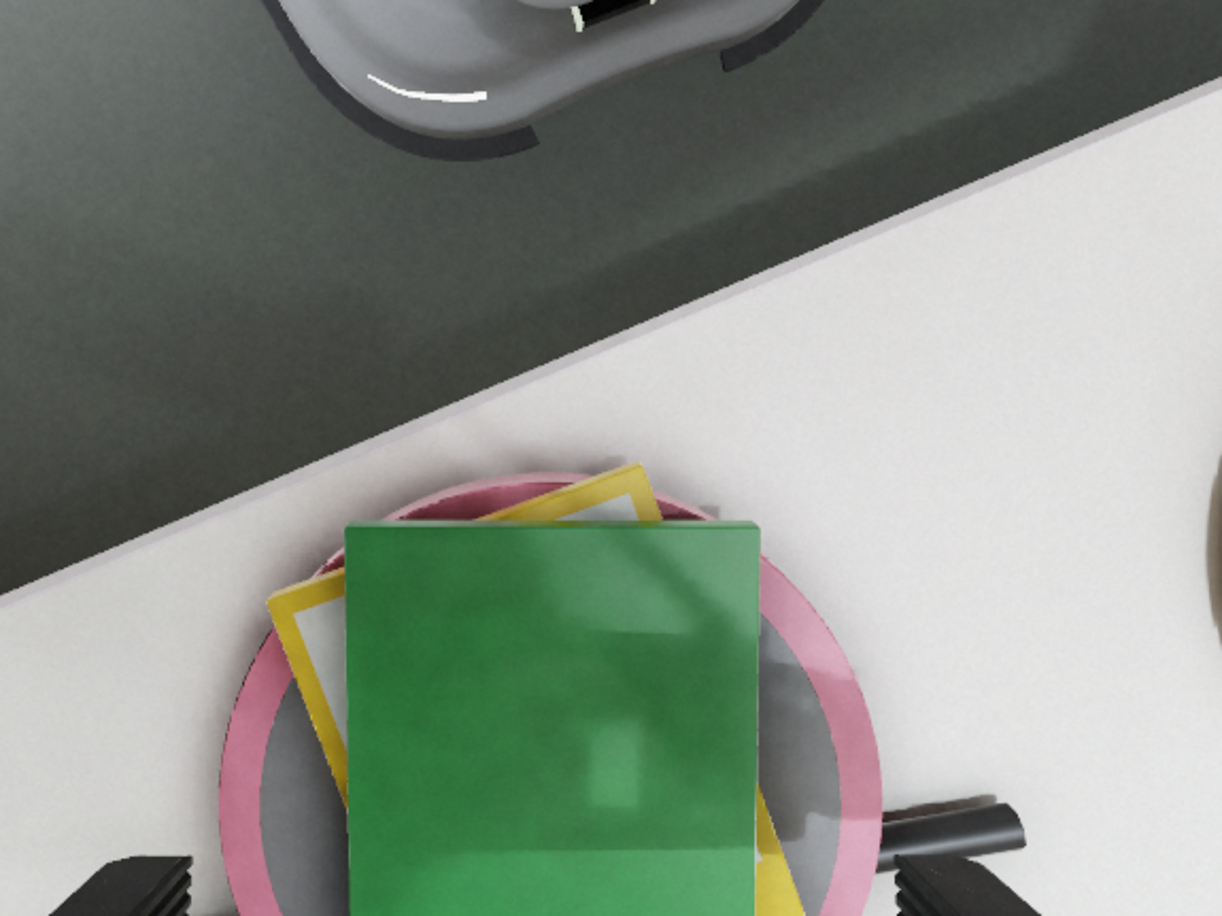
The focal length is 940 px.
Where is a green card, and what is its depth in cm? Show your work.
Pixel: (498, 783)
Endpoints: (348, 805), (756, 805)
Size in pixels = 756 - 348 = 408 px
Physical size ≈ 5.4 cm
Distance from the camera = focal length × physical size / size in pixels = 940 × 5.4 / 408 = 12.4 cm
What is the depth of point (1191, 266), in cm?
13.6
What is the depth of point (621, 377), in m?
0.14
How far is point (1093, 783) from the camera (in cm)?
14.0
